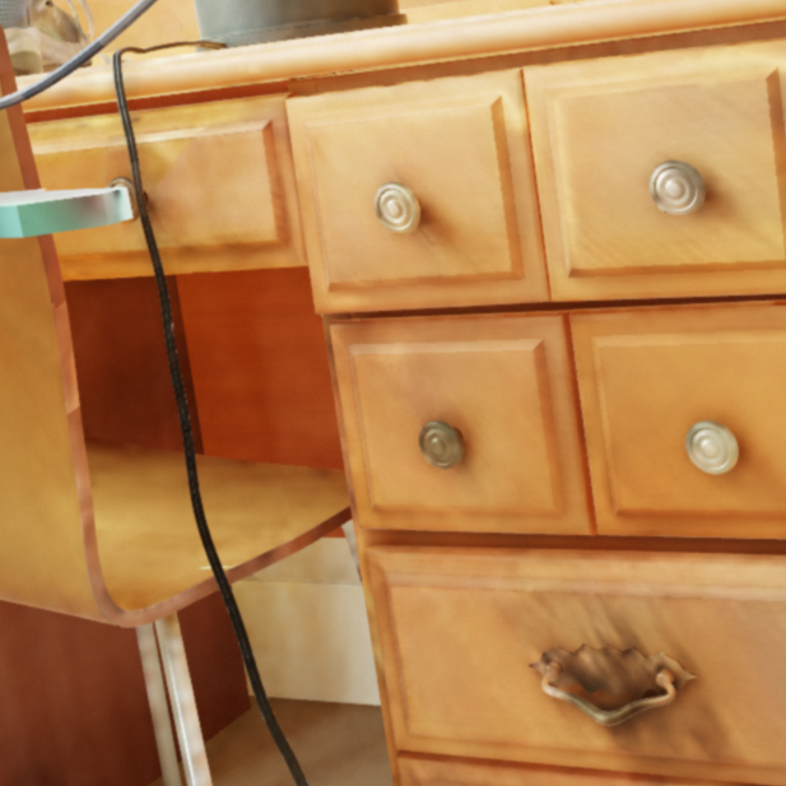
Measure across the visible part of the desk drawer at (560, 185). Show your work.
True size: about 14.3 cm
Opposite edges: (547, 63), (573, 300)
Apparent size = sqrt((573 - 547)^2 + (300 - 63)^2) = 238 px
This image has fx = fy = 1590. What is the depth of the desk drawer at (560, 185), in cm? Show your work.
Distance from the camera = focal length * true size / apparent size = 1590 * 14.3 / 238 = 95.5 cm
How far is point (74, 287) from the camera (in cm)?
157.9
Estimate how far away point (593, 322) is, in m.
0.973
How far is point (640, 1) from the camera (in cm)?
91.4
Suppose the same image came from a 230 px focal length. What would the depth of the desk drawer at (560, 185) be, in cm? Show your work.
Distance from the camera = focal length * true size / apparent size = 230 * 14.3 / 238 = 13.8 cm
